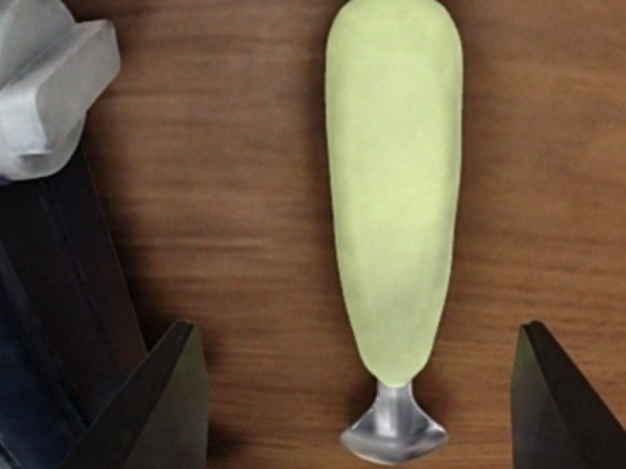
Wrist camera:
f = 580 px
Prompt: How far apart, point to point, are the spoon at (396, 177) and the surface at (271, 69)?
Response: Around 1.1 inches

Prompt: need distance the surface at (148, 37) to the surface at (160, 59)
Response: Around 0.2 inches

Prompt: Work out how far the spoon at (396, 177) is from the camera's viewpoint.
Response: Around 3.5 inches

Prompt: In this image, is the surface at (160, 59) over 5.5 inches away from the camera?
Response: Nope

Prompt: Is the surface at (148, 37) or is the surface at (256, 252) the farther one from the camera?
Response: The surface at (256, 252)

